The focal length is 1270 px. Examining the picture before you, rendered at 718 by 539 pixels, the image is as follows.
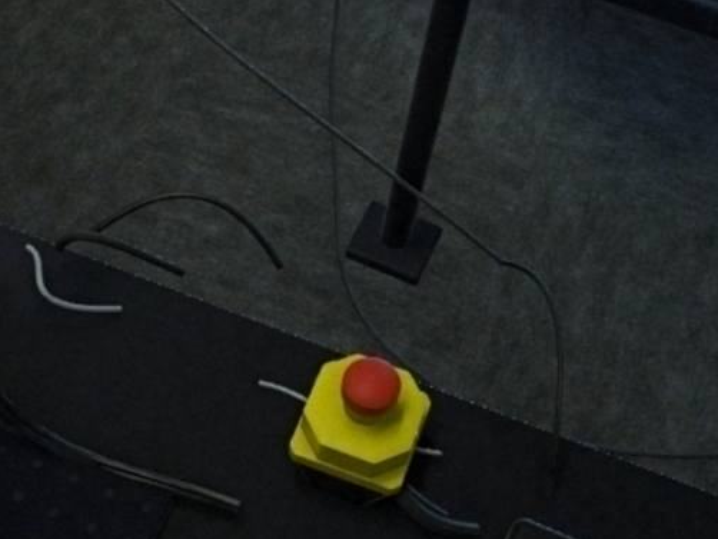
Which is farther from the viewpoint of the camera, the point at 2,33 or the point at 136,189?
the point at 2,33

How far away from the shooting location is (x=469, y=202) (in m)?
2.084

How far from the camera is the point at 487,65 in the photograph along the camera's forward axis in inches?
89.56

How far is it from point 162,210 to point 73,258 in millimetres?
1078

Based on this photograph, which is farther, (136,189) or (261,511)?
(136,189)

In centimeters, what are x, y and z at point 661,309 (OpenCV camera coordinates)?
(47.7, 6.3, 200.4)

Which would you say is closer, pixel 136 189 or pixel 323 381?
pixel 323 381

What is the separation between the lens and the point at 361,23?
2.298 m

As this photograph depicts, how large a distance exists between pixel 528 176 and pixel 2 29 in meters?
0.933

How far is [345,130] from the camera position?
214.2 centimetres

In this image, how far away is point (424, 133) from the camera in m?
0.847

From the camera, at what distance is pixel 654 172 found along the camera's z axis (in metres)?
2.173

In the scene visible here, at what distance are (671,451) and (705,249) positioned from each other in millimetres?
394

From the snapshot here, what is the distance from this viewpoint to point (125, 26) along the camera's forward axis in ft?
7.290

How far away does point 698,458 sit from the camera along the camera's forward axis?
6.067ft

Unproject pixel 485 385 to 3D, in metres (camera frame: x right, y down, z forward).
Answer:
(0.187, 0.172, 1.882)

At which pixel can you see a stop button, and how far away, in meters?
(353,462), 0.798 meters

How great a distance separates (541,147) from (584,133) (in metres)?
0.090
